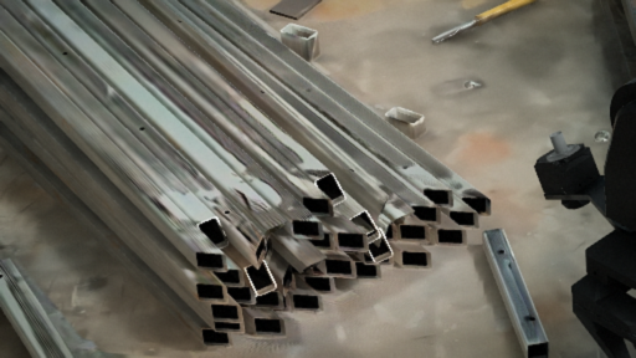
depth reading for the short steel tube @ (523, 313): 151 cm
the long steel tube @ (230, 218) compared to pixel (609, 172), nearer: Pixel (609, 172)
pixel (559, 322) range from camera: 152 cm
point-to-point distance the short steel tube @ (523, 313)–the long steel tube @ (230, 218): 20 cm
